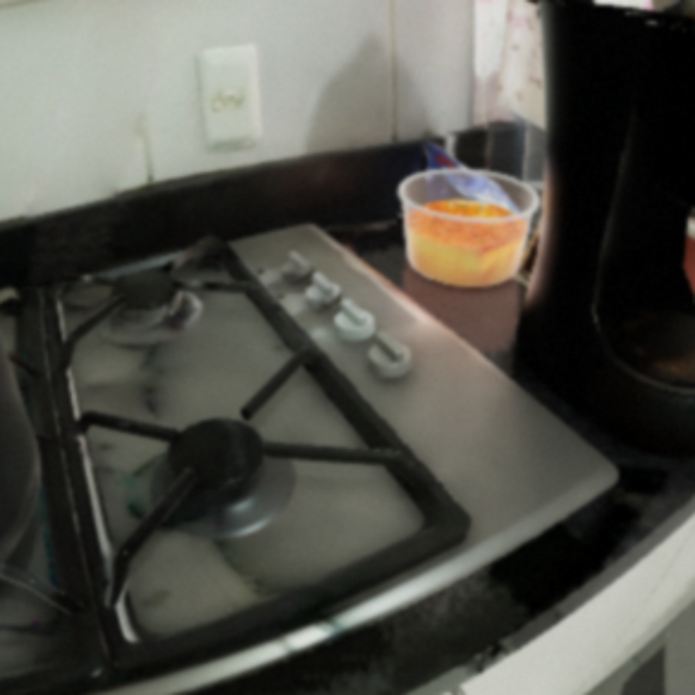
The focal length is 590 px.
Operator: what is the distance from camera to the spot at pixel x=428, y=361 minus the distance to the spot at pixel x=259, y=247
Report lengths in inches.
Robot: approx. -7.6 inches
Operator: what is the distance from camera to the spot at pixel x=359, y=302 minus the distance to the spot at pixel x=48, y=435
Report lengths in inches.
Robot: approx. 7.4 inches
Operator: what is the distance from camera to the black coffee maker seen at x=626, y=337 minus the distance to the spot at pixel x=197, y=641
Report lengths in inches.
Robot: approx. 6.9 inches
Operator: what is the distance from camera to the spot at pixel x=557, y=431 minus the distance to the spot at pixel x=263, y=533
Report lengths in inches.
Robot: approx. 2.8 inches
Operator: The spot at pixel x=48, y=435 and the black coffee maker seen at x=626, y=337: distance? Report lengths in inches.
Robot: approx. 18.5 inches
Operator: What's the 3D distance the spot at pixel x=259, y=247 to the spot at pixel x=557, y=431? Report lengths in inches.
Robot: approx. 16.8 inches
